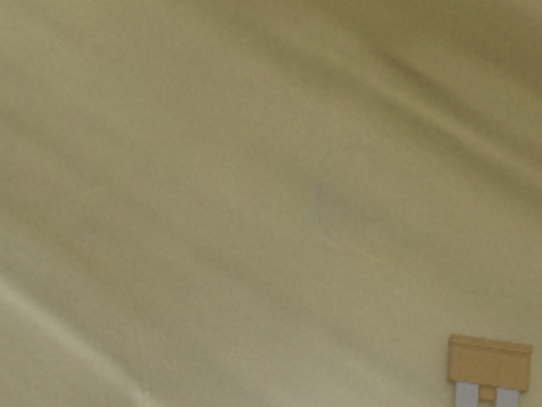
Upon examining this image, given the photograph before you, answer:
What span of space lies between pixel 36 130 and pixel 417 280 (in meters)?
0.103

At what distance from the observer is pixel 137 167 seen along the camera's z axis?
204 millimetres

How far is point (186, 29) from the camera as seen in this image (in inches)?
8.76

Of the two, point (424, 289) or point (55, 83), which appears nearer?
point (424, 289)

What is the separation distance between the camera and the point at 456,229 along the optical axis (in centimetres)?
19.9

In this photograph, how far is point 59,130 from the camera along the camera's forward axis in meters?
0.208

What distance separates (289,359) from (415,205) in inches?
1.96

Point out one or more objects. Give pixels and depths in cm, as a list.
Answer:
- amber fuse [484,368]: 18.0 cm

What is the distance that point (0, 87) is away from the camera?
0.699 ft

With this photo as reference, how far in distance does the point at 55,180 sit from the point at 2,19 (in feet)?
0.172

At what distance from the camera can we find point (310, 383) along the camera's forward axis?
18.1cm

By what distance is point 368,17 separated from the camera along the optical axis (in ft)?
0.740

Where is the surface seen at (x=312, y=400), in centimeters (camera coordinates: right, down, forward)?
(0.9, 4.4, 17.9)

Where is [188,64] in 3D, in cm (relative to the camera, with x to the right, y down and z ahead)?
(-2.2, -3.6, 21.8)

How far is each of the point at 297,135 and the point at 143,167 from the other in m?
0.040

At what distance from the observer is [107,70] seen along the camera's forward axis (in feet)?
0.709
